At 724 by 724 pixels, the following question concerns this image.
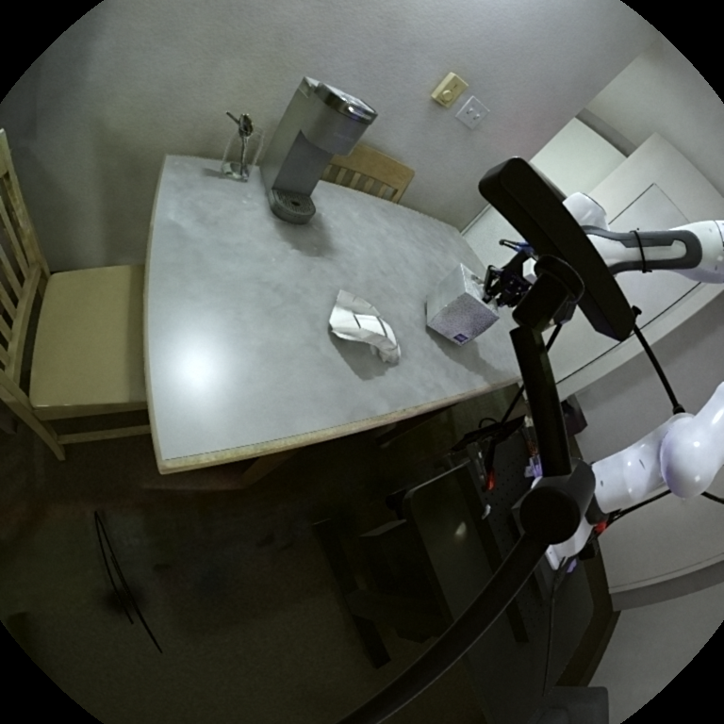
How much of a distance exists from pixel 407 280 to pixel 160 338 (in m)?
0.60

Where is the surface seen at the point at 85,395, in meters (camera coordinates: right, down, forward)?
(-0.608, 0.073, 0.477)

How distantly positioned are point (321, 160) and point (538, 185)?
0.61 meters

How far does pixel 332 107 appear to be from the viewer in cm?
42.4

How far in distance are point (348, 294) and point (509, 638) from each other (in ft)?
2.63

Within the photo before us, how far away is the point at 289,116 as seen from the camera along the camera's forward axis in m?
0.55

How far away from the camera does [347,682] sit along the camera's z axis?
2.341 feet

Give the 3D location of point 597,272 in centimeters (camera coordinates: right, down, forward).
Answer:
(16.5, -6.3, 16.5)

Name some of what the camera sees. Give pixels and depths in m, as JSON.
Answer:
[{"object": "chair", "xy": [106, 360], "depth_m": 0.539}, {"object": "white tissue", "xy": [356, 307], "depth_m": 0.578}, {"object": "gray coffee maker", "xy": [320, 117], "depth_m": 0.448}, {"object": "glass jar", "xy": [238, 169], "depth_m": 0.586}, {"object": "tissue box", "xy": [466, 293], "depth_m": 0.595}]

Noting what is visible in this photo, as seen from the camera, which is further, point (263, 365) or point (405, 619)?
point (405, 619)

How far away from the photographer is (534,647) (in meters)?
0.41

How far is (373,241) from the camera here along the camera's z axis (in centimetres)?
78.5

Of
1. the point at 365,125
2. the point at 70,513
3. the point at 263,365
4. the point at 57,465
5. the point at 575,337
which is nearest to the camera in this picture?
the point at 263,365

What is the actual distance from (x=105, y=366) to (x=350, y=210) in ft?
2.53

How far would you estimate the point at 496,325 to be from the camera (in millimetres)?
941

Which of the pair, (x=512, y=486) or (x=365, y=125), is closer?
(x=365, y=125)

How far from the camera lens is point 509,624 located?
426 millimetres

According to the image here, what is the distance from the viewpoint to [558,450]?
163 mm
